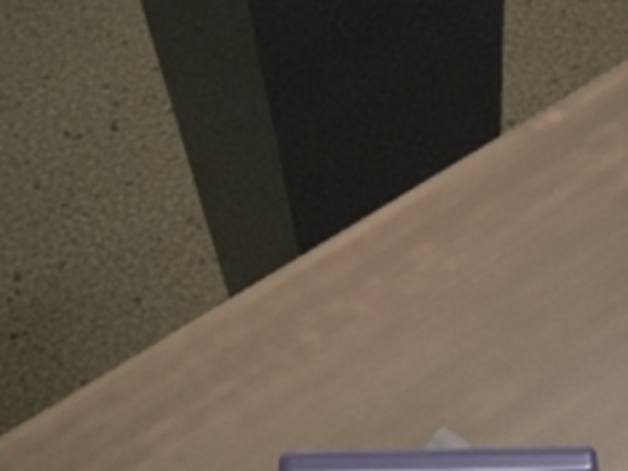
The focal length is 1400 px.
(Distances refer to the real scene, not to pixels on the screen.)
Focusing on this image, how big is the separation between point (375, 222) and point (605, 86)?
7.0cm

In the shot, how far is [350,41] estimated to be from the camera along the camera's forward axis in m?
0.66

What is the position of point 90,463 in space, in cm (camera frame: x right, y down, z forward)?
(-4.9, 5.0, 30.7)

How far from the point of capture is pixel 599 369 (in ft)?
1.01

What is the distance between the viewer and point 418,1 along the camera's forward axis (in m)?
0.67

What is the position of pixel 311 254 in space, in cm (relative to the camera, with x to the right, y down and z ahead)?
(0.0, 0.5, 33.1)

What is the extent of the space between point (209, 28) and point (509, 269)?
38.0 centimetres

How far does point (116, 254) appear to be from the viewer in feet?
4.75

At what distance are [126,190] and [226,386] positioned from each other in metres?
1.19

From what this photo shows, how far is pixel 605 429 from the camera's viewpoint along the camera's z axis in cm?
29.9

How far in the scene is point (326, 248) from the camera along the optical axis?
0.33 metres

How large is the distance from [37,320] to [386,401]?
1146 millimetres

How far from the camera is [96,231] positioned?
1467 mm

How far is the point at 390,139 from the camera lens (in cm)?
74.0

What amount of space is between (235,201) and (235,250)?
0.284 ft

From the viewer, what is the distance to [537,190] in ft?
1.10

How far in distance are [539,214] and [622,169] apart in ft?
0.08

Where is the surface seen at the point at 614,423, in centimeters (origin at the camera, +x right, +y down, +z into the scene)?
(6.5, 4.1, 30.0)
